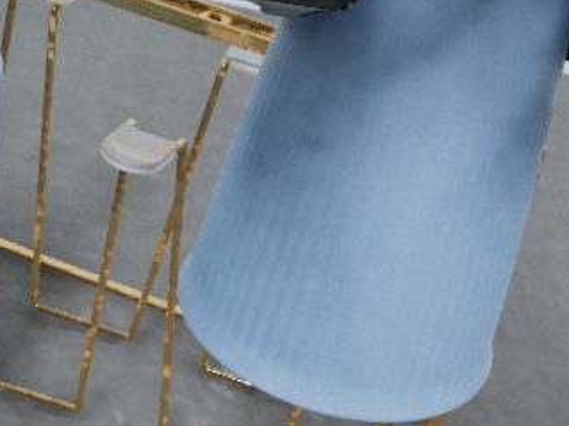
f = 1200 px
the gold wire cup rack at x=138, y=150 → the point at x=305, y=31 length (m): 0.130
the point at x=382, y=360 → the point at x=100, y=339 length (m): 0.270
the point at x=436, y=407 → the point at x=213, y=18 length (m): 0.171
the point at x=63, y=150 → the point at x=366, y=229 length (m): 0.411
foreground pick, the point at x=382, y=360 vs the gold wire cup rack at x=138, y=150: point at x=382, y=360
depth reading for the point at x=436, y=407 (m): 0.284
